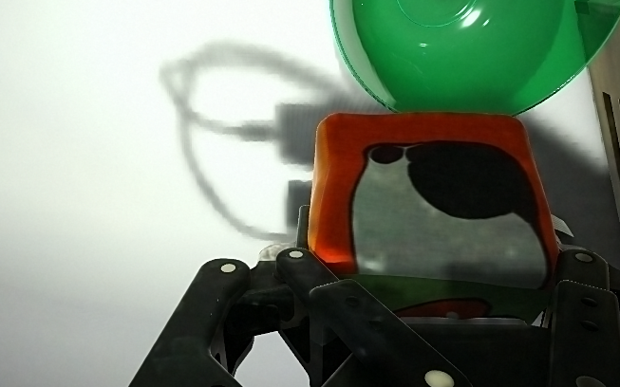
nearer to lens (the spot at pixel (278, 371) / the spot at pixel (114, 147)) = spot at pixel (114, 147)
distance from the spot at pixel (271, 89) to the spot at pixel (278, 371) (inches) = 12.5
the spot at pixel (615, 152) camera range (inches) = 13.3
nearest pick (the spot at pixel (271, 89), the spot at pixel (535, 299)) = spot at pixel (535, 299)
camera-to-spot at pixel (332, 138) distance (inches) = 6.2
distance from the spot at pixel (327, 206) to the spot at pixel (535, 299) (inches) = 2.5
